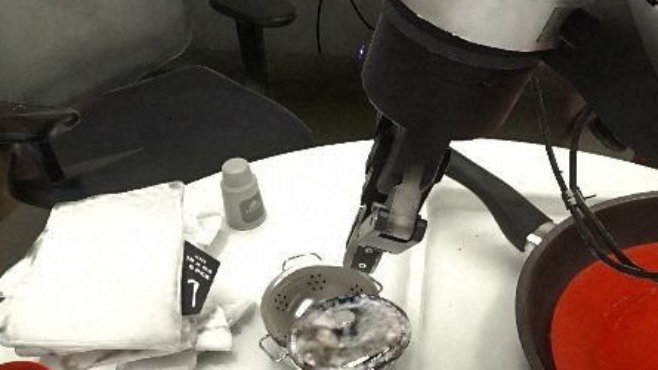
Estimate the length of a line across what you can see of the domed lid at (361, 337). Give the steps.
True size ≈ 9.6 cm
Endpoints: (286, 337), (410, 337)
Size in the image = 410 − 286 = 124 px
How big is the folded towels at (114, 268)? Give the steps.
True size ≈ 14.1 cm
Endpoints: (28, 268), (181, 268)
Size in the image = 181 − 28 = 153 px
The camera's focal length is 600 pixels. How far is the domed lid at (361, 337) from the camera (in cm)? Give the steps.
Depth = focal length × true size / size in the image = 600 × 9.6 / 124 = 46.5 cm
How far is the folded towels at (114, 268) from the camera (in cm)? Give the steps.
Depth = focal length × true size / size in the image = 600 × 14.1 / 153 = 55.3 cm
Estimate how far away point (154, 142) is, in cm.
120.0
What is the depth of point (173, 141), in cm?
119.6
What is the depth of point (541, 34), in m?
0.232
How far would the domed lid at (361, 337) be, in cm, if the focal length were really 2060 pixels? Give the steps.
Depth = focal length × true size / size in the image = 2060 × 9.6 / 124 = 159.5 cm
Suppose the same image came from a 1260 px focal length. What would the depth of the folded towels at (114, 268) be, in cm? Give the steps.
Depth = focal length × true size / size in the image = 1260 × 14.1 / 153 = 116.1 cm
